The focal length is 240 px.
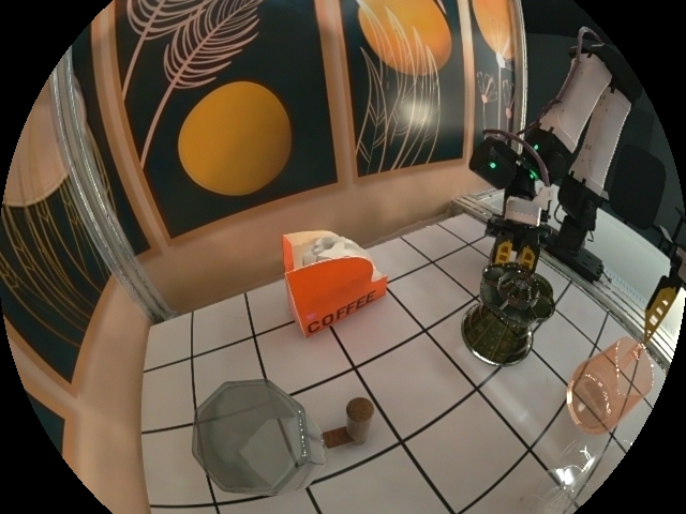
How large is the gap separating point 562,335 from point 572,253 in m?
0.204

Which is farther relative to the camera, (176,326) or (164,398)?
(176,326)

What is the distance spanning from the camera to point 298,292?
21.7 cm

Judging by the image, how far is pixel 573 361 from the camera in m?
0.185

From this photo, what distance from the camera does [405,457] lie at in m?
0.160

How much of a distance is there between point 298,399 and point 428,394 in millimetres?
138

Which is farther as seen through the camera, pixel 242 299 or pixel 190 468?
pixel 242 299

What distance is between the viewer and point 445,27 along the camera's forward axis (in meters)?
0.304

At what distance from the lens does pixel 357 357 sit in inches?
10.19

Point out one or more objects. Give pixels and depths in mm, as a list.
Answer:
- grey glass pot (269, 459): 101 mm
- orange coffee filter package (331, 280): 229 mm
- dark green dripper (522, 302): 187 mm
- transparent container (575, 394): 135 mm

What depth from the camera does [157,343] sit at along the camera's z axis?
0.280 m

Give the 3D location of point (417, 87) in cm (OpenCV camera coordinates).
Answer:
(14.7, -33.6, 37.0)

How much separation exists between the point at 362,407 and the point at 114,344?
34.3 cm

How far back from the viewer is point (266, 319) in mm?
315

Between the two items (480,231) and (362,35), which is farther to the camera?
(480,231)

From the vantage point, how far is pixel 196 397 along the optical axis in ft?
0.708

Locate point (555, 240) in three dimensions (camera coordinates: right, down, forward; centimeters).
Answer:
(43.3, -3.4, 34.7)

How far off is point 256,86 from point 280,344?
36.4 centimetres
